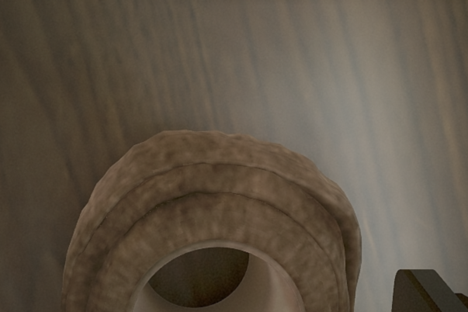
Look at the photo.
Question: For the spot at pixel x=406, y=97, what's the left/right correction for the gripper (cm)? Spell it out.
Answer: seven centimetres to the right

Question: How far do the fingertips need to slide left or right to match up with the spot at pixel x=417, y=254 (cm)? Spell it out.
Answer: seven centimetres to the right

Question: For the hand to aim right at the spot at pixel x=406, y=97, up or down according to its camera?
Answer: up

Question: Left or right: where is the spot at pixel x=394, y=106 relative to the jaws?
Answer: right

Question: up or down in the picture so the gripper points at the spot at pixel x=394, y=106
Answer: up

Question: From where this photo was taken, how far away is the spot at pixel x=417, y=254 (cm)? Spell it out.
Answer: twenty-two centimetres

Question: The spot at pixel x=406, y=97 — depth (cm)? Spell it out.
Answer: twenty-one centimetres

